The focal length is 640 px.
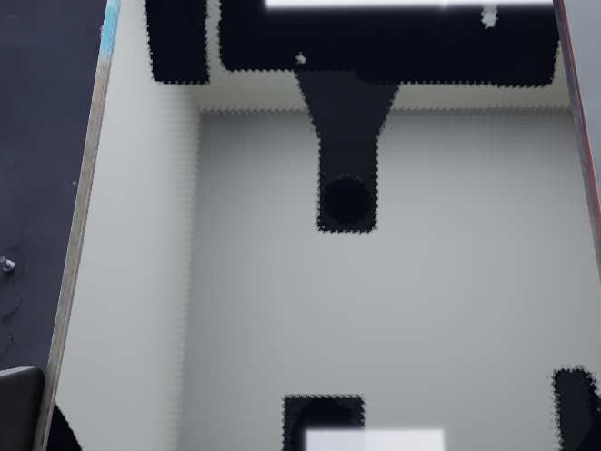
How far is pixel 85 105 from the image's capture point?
248 mm

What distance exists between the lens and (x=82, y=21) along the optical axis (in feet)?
0.874

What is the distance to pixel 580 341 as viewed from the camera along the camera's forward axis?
3.34 inches

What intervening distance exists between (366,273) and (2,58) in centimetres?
22.3

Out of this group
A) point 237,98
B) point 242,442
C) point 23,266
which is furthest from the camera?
point 23,266

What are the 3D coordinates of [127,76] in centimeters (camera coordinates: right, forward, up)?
(-2.8, 10.4, 2.4)

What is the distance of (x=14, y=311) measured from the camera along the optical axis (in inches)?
8.33

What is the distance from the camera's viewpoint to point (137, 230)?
0.306ft

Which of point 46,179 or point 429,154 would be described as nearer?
point 429,154

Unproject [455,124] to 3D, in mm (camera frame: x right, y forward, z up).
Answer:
(24, 99, 16)

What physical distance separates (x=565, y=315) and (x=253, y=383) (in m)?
0.043

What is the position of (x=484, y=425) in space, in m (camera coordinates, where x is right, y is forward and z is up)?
(0.023, 0.081, -0.025)

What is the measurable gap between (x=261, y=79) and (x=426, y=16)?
0.030 m

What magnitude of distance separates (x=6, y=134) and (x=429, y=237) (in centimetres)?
20.0

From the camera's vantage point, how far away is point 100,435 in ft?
0.268

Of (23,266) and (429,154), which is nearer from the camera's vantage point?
(429,154)

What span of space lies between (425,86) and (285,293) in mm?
41

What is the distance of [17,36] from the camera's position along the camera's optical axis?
263 mm

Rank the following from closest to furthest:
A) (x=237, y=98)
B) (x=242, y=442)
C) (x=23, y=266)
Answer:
1. (x=242, y=442)
2. (x=237, y=98)
3. (x=23, y=266)

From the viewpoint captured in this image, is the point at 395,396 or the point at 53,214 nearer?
the point at 395,396

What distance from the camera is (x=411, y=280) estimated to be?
0.089 metres

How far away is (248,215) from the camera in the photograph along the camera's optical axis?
0.094 m

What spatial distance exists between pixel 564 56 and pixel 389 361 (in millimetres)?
58
